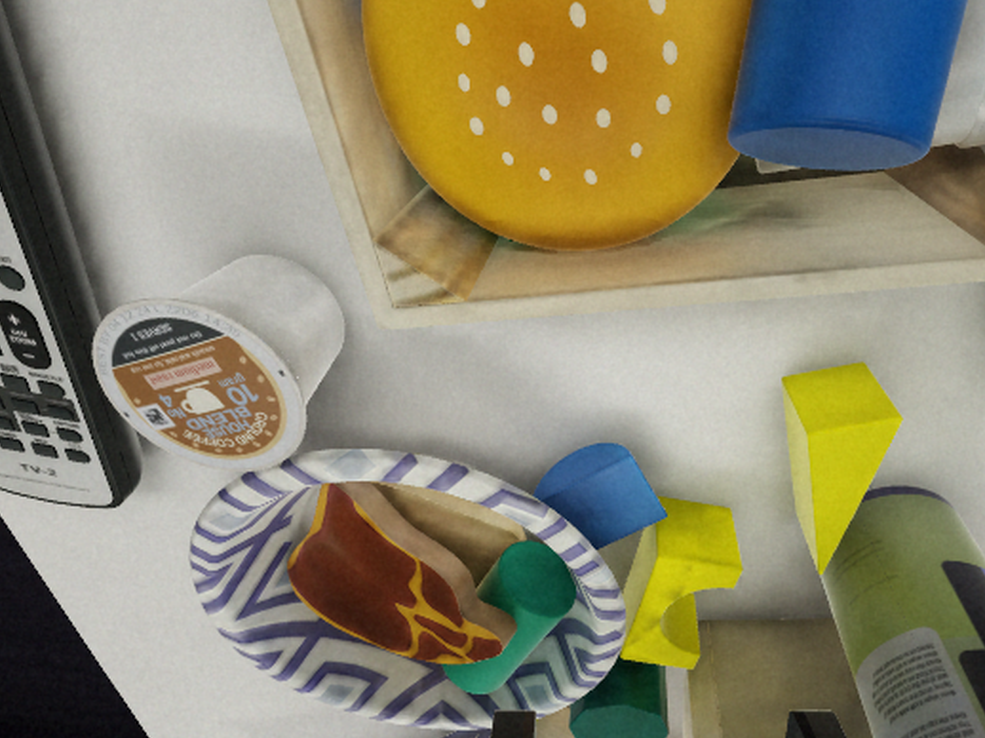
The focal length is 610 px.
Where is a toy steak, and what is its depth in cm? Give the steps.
Pixel: (354, 550)
Endpoints: (312, 521), (474, 661)
Size in pixels = √((474 − 312)² + (661 − 521)²) = 214 px
Actual size ≈ 7.5 cm
Distance from the camera = focal length × actual size ÷ size in pixels = 610 × 7.5 ÷ 214 = 21.4 cm
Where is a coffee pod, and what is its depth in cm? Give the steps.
Pixel: (246, 352)
Endpoints: (195, 283), (268, 467)
Size in pixels = √((268 − 195)² + (467 − 283)²) = 198 px
Actual size ≈ 4.9 cm
Distance from the camera = focal length × actual size ÷ size in pixels = 610 × 4.9 ÷ 198 = 15.1 cm
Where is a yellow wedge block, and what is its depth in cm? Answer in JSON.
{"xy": [833, 407], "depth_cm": 17.1}
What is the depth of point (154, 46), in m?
0.15
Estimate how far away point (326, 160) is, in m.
0.10
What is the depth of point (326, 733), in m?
0.34
